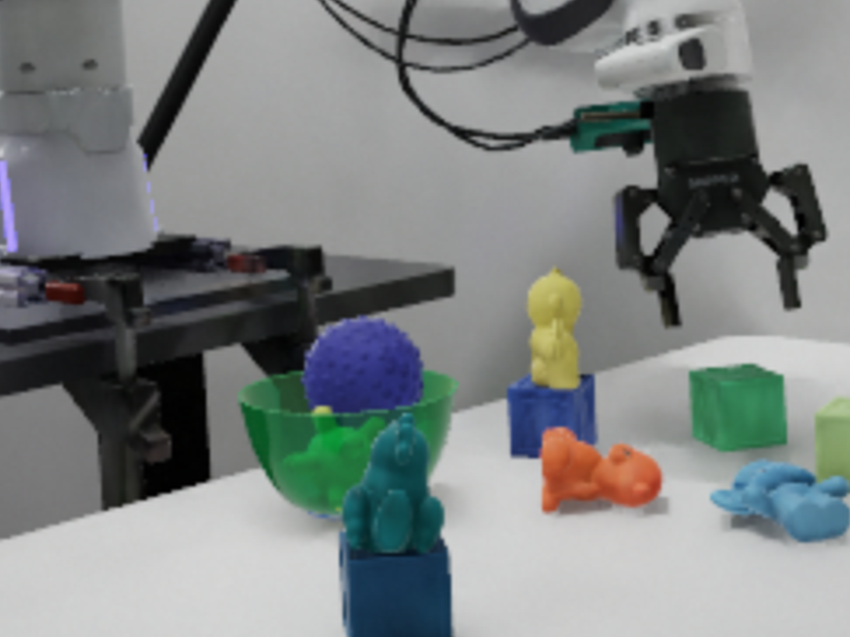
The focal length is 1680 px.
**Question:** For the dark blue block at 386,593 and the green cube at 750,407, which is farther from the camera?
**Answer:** The green cube.

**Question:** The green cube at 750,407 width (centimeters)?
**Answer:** 7.4 cm.

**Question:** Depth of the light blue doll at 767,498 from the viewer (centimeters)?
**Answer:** 105.5 cm.

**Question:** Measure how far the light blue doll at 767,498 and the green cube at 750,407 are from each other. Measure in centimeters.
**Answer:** 21.2 cm.

